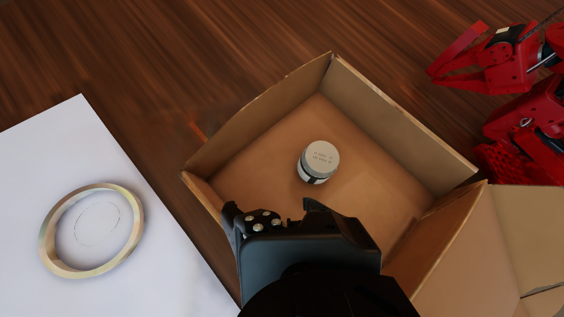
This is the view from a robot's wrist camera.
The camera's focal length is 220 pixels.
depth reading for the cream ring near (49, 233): 22 cm
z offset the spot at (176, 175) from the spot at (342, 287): 18 cm
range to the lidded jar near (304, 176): 25 cm
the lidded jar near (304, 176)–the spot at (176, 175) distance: 15 cm
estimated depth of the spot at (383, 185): 28 cm
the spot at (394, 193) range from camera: 28 cm
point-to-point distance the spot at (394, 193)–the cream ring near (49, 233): 38 cm
